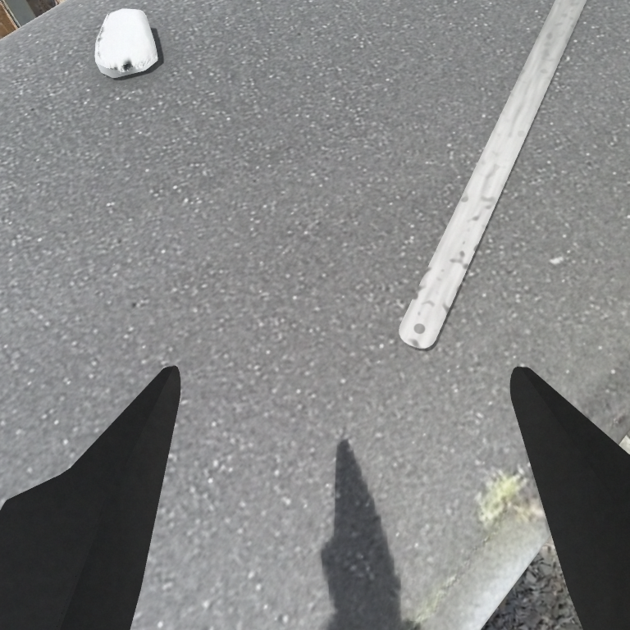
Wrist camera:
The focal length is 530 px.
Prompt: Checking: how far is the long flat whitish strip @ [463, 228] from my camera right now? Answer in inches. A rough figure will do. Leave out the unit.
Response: 8

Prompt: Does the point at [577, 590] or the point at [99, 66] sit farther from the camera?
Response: point at [99, 66]

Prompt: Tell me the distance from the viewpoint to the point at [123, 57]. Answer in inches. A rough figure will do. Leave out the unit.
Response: 10

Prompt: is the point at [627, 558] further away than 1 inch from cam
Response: Yep

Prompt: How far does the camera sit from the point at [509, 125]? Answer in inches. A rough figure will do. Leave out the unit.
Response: 9

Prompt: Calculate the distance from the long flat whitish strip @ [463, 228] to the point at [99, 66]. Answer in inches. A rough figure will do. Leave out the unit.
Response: 7

